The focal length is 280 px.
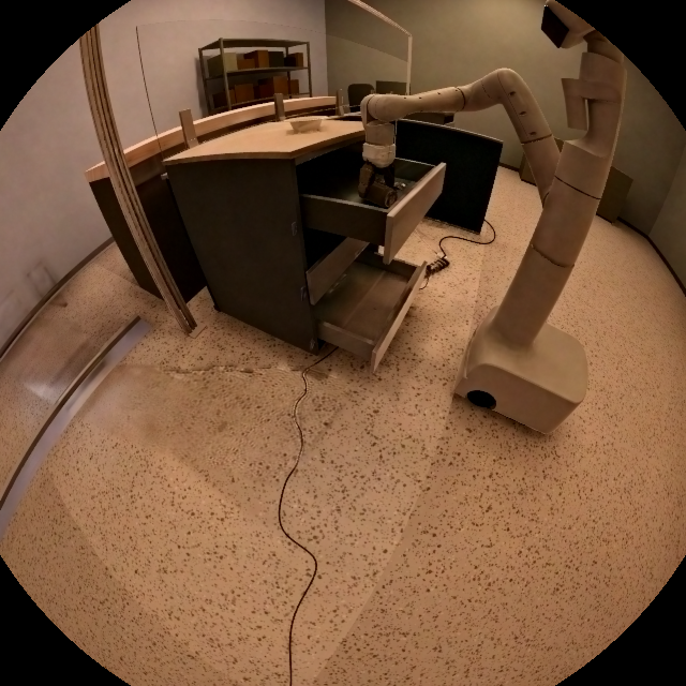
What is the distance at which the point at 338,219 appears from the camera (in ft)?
2.148

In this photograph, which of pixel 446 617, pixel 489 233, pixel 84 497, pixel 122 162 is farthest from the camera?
pixel 489 233

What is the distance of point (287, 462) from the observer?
3.072 ft

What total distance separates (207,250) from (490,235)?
2050 millimetres

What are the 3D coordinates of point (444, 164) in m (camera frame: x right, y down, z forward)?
(0.382, -0.673, 0.850)

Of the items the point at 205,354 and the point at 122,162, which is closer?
the point at 122,162

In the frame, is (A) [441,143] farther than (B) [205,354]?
Yes

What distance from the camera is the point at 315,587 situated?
2.140 feet

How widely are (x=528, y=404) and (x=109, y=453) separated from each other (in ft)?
5.865

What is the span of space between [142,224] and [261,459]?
103.8 centimetres

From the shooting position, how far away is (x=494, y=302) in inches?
56.42

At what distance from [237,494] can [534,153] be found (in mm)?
1471

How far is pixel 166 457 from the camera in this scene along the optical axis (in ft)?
3.021

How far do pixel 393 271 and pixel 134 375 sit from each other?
4.778ft

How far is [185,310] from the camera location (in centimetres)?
124.9

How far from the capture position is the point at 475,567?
0.658 m

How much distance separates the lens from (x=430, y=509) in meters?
0.813

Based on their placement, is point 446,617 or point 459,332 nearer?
point 446,617

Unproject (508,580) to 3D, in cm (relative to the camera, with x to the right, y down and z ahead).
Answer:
(58.7, 84.2, 60.0)

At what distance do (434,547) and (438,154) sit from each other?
2276 millimetres

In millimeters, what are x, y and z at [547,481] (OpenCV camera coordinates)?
(827, 562, 813)

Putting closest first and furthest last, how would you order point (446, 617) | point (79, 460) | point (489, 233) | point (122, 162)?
1. point (446, 617)
2. point (122, 162)
3. point (79, 460)
4. point (489, 233)

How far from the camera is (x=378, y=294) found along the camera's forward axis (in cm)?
125.4
